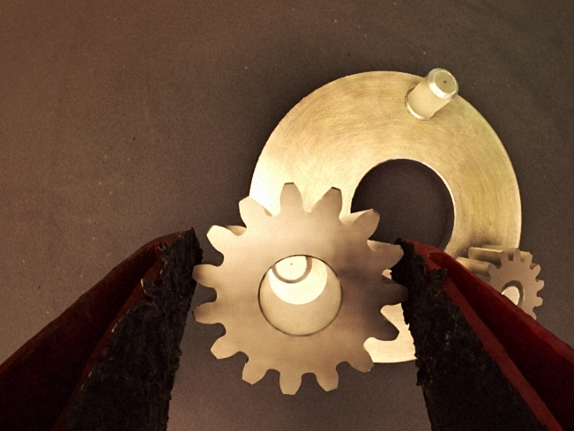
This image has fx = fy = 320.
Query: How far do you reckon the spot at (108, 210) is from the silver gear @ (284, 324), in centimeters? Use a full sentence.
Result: The distance from the spot at (108, 210) to the silver gear @ (284, 324) is 12 centimetres.
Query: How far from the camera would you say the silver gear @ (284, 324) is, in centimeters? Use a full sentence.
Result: The estimated depth of the silver gear @ (284, 324) from the camera is 6 centimetres.
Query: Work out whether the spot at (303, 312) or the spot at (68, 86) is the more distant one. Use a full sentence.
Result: As for the spot at (303, 312) and the spot at (68, 86), the farther away is the spot at (68, 86).
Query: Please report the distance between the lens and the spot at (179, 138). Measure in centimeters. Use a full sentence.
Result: The depth of the spot at (179, 138) is 14 centimetres.
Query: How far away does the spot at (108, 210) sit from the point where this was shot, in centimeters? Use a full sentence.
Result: The spot at (108, 210) is at a depth of 14 centimetres.
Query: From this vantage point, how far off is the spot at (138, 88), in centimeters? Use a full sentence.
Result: The z-distance from the camera to the spot at (138, 88) is 14 centimetres.
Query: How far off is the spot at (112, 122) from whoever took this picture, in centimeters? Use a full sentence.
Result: The spot at (112, 122) is at a depth of 14 centimetres.
